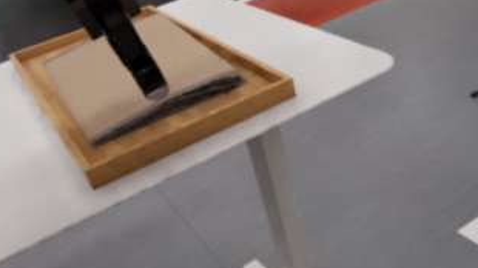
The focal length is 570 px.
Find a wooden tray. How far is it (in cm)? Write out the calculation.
Pixel: (202, 120)
Endpoints: (86, 176), (288, 85)
Size in pixels = sqrt((288 - 86)**2 + (176 - 85)**2) = 222 px
Real size ~ 25.2 cm
Distance = focal length * real size / size in pixels = 570 * 25.2 / 222 = 64.7 cm
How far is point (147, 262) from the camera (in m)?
1.73
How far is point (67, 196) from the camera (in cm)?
60.0
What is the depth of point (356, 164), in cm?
195.2
